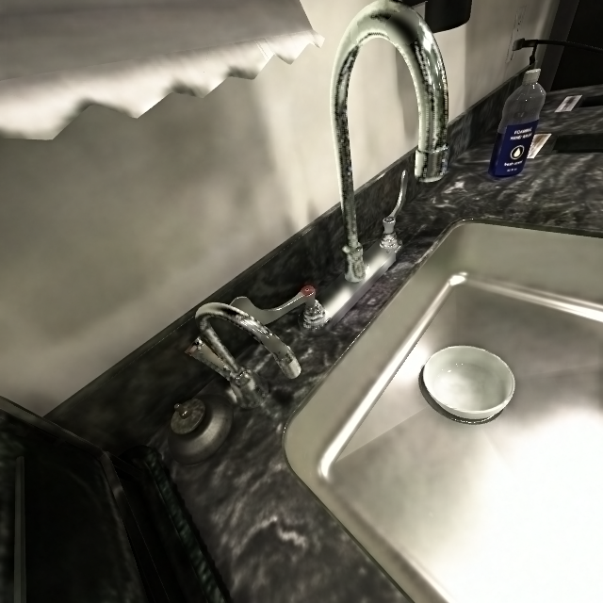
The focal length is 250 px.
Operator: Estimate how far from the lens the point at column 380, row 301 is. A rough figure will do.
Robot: 38 centimetres
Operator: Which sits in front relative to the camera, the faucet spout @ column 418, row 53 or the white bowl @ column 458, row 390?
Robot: The faucet spout
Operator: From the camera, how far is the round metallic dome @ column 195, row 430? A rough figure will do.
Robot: 28 centimetres
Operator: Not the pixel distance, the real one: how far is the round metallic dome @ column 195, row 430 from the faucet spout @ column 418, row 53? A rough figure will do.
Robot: 37 centimetres
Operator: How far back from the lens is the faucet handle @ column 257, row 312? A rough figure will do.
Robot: 30 centimetres
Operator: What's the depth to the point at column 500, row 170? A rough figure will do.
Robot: 56 centimetres
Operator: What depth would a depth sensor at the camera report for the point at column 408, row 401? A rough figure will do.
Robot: 41 centimetres
